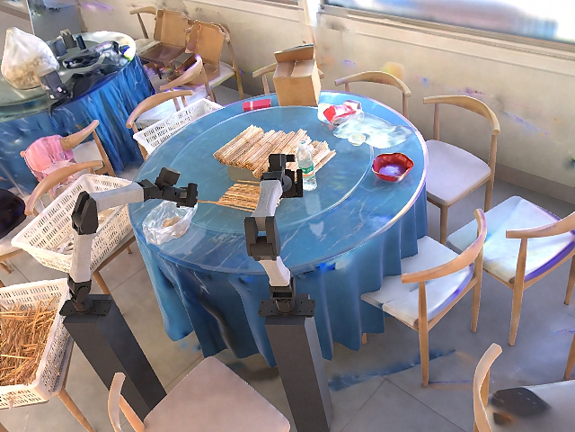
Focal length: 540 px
In camera coordinates, the brown cardboard box @ (x=303, y=87) has a depth of 2.84 m.
Checking the chair @ (x=429, y=289) against the translucent plastic sheet @ (x=356, y=125), the one with less depth is the chair.
The nearer to the camera, of point (x=16, y=406) and point (x=492, y=174), is point (x=16, y=406).
The depth of the red bowl @ (x=393, y=173) is 2.36 m.
Point (x=99, y=256) is at a depth of 2.75 m.
The estimated depth of point (x=91, y=262) from the camera is 2.65 m.
The camera is separated from point (x=475, y=103) by 2.76 m.
